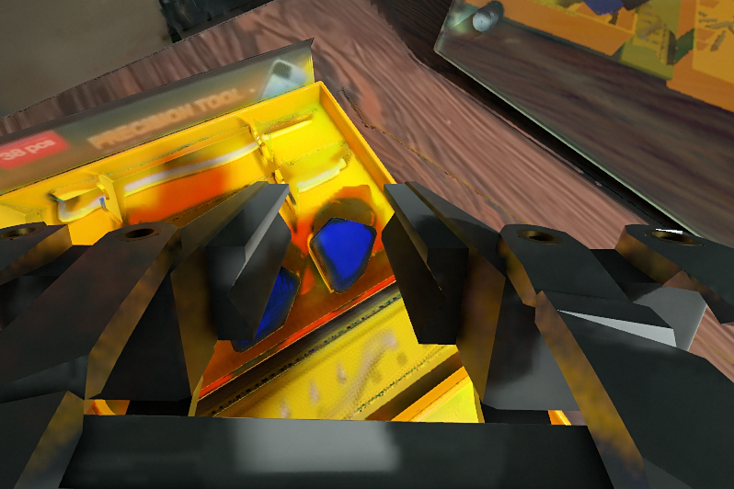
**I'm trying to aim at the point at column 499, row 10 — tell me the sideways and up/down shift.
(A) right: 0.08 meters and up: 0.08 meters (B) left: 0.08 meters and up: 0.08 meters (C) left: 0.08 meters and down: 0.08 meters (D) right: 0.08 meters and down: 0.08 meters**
A

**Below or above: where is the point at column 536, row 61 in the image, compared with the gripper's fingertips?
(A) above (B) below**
A

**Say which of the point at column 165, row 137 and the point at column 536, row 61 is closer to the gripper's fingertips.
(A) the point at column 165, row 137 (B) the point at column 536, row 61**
A

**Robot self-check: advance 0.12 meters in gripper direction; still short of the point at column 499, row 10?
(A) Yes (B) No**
B

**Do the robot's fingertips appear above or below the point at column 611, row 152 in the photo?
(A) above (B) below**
B

